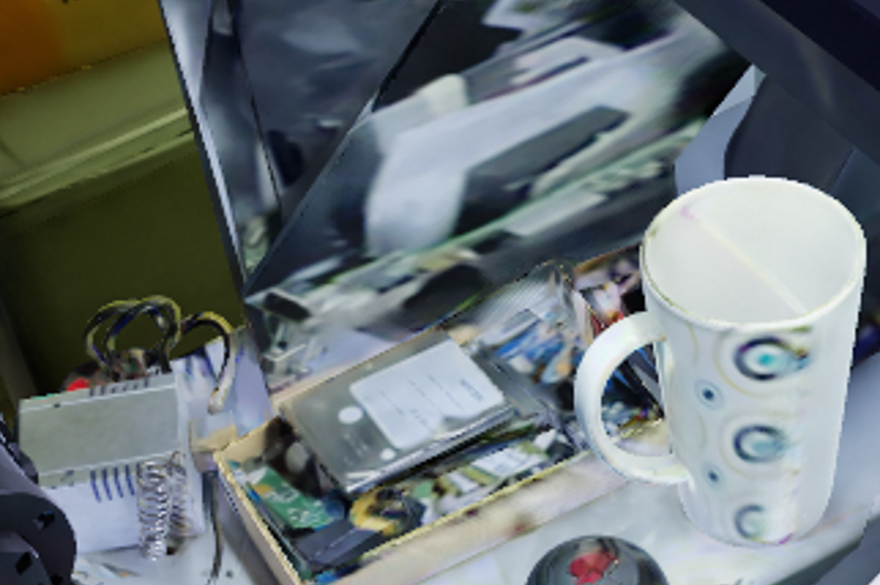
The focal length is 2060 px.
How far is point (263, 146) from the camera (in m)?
0.918
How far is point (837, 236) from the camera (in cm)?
83.5
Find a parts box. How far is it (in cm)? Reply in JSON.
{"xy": [564, 493], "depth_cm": 92.7}
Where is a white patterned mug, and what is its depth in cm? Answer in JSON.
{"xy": [761, 356], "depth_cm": 80.2}
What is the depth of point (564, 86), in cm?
94.0
